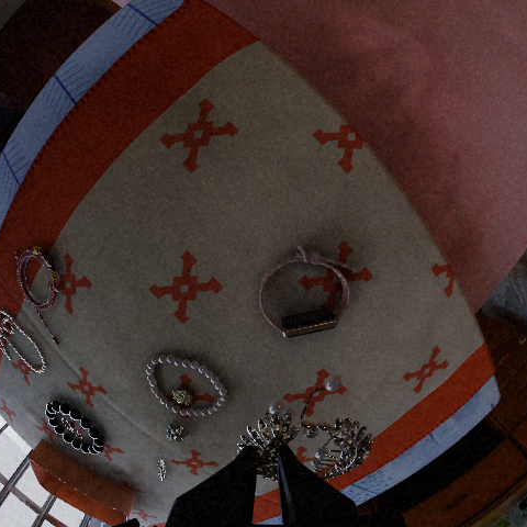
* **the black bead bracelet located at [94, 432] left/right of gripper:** Left
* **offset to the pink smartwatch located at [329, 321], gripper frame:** 1.8 in right; 2.3 in up; 2.5 in forward
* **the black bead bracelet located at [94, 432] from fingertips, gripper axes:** 8.2 in left; 4.0 in down; 3.4 in forward
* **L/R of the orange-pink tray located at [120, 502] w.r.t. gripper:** Left
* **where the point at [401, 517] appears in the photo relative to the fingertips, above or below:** Below
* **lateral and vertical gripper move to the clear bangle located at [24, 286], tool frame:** 9.9 in left; 3.0 in up
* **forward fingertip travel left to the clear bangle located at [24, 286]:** 2.5 in
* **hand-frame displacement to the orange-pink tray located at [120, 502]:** 8.8 in left; 10.2 in down; 3.5 in forward
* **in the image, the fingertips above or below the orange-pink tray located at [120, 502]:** Above
